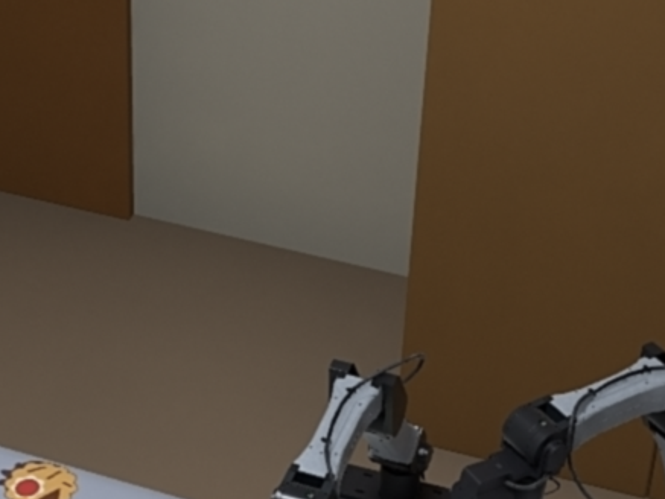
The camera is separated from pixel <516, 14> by 11.9 feet.
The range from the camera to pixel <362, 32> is 14.3 feet.
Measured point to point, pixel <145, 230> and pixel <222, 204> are 0.6 feet apart.
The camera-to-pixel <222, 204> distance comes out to 15.4 feet.
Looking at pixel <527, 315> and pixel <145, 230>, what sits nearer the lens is pixel <527, 315>.
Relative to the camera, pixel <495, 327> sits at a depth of 13.0 feet.
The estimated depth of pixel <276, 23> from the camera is 14.4 feet.
